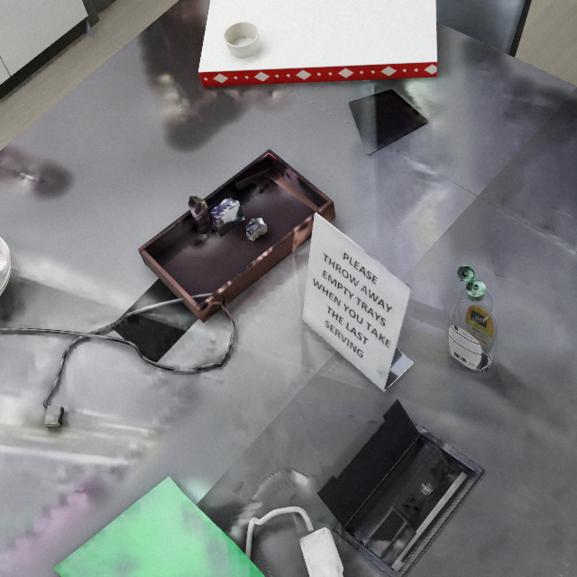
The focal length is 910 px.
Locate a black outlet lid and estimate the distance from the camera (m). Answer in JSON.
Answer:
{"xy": [381, 448], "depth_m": 1.443}

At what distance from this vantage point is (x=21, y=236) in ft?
5.984

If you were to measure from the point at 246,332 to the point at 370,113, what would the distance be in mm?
558

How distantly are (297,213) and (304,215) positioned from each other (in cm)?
1.4

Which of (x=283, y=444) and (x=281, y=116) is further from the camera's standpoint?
(x=281, y=116)

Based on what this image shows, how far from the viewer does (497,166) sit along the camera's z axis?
176.3 cm

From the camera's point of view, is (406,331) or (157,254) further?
(157,254)

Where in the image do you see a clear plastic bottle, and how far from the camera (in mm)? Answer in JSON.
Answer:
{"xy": [475, 344], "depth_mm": 1456}

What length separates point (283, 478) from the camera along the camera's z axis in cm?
148.2

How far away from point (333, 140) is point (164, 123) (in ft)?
1.215

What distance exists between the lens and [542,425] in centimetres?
147.3

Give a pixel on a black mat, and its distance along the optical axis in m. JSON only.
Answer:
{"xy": [393, 118], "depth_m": 1.859}

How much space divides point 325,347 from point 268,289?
0.165 meters

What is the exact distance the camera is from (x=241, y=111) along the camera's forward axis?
6.326 feet

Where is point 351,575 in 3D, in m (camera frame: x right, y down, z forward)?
(0.096, 0.439, 1.385)

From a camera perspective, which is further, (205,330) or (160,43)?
(160,43)

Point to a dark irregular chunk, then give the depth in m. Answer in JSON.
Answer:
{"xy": [198, 203], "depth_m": 1.690}

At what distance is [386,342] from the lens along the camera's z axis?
4.803 feet

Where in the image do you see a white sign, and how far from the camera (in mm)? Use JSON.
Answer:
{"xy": [345, 273], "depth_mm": 1461}

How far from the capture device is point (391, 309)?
4.631ft

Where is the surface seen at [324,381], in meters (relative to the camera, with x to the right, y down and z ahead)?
(0.061, 0.161, 1.565)

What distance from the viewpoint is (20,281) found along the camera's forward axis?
1.764m
